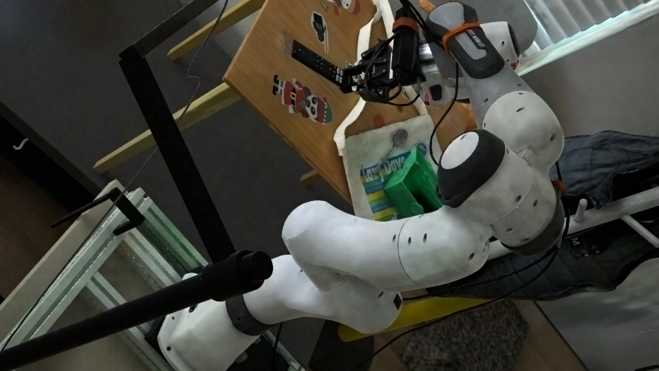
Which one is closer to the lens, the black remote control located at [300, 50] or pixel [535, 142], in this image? Pixel [535, 142].
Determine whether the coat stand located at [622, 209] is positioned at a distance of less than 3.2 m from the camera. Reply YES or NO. YES.
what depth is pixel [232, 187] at Around 2.47 m.
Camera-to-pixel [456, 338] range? Around 3.62 m.
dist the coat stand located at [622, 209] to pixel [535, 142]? Around 0.78 m.
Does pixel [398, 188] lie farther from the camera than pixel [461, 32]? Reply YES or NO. YES.
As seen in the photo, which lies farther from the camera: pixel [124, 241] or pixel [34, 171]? Pixel [34, 171].
